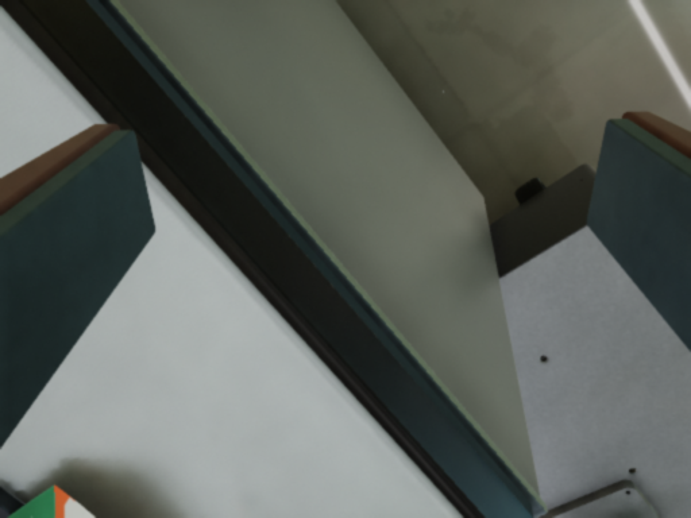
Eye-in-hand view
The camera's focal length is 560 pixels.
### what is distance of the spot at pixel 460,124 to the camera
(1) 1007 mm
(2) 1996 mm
1

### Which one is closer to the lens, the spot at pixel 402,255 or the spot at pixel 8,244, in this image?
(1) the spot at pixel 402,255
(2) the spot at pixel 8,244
2

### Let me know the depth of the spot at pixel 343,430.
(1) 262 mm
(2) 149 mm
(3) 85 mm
1

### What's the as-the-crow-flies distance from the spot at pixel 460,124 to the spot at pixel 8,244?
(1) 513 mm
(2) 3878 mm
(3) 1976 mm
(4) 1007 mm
4

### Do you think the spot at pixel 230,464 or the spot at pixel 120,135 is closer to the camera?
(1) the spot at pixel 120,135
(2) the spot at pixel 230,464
1

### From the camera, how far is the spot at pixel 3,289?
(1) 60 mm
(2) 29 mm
1

